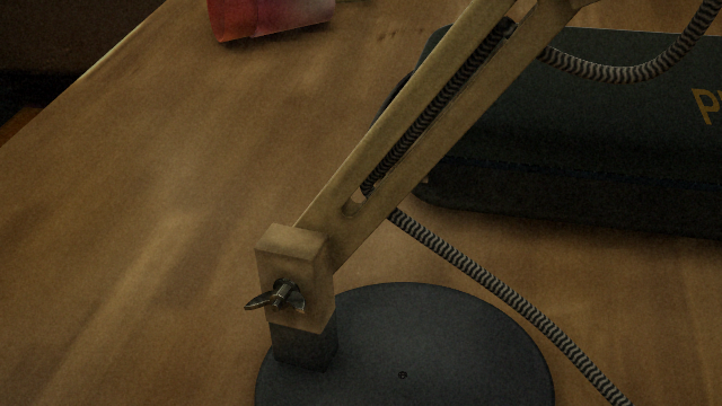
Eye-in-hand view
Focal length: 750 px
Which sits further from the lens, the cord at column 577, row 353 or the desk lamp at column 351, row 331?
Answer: The desk lamp.
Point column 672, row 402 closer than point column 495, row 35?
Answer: No.
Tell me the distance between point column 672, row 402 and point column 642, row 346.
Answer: 37 millimetres.
